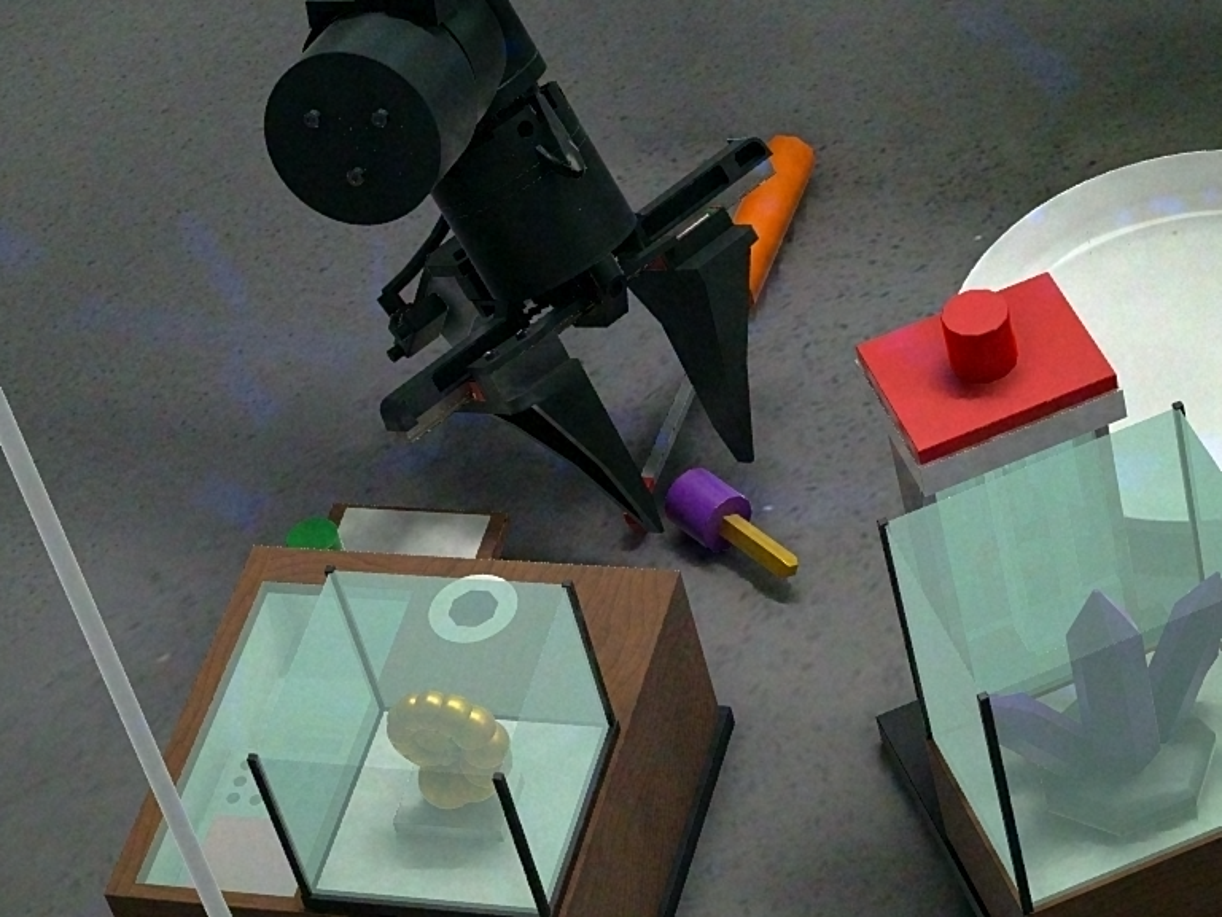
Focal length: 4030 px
> How long is the red lid at <1017, 370> from one end to the other in metres? Answer in JSON.
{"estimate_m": 0.07}
> is the red lid at <1017, 370> over 0.024 m wide
Answer in JSON.
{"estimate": true}
